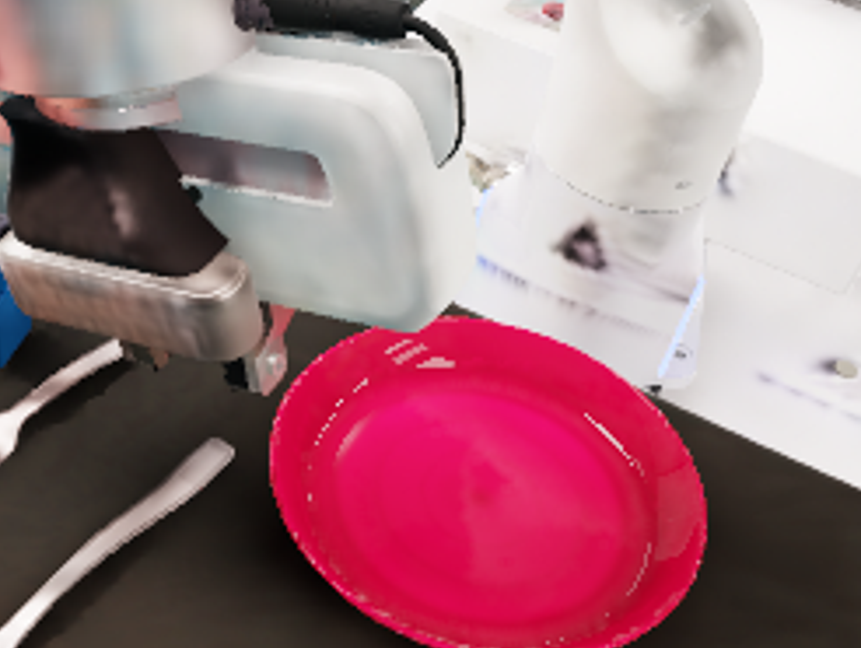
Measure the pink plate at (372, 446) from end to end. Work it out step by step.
Actual size ≈ 18.5 cm
Edges: (277, 420), (699, 561)
Apparent size = √((699 - 277)² + (561 - 420)²) = 445 px
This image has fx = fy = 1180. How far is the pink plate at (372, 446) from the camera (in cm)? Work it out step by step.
Distance = focal length · actual size / apparent size = 1180 · 18.5 / 445 = 49.1 cm
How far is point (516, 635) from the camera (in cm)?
46.4
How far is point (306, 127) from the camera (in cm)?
31.0
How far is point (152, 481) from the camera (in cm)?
48.9
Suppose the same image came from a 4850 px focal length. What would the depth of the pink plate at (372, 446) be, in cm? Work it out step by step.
Distance = focal length · actual size / apparent size = 4850 · 18.5 / 445 = 201.6 cm
